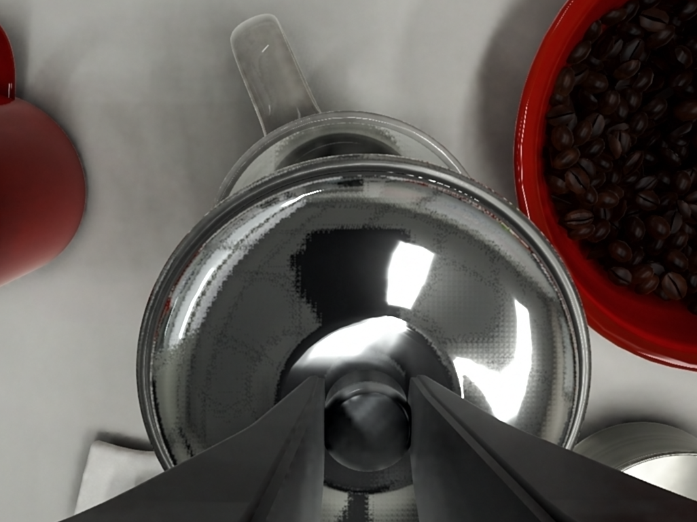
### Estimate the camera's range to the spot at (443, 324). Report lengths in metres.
0.107 m.

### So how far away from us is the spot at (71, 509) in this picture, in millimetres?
283 mm.

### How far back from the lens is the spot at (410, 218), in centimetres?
10.5 cm.

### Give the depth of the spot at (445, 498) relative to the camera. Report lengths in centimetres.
7.3 cm.

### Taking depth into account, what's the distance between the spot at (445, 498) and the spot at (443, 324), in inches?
1.5 in.

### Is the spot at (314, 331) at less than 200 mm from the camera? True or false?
True.

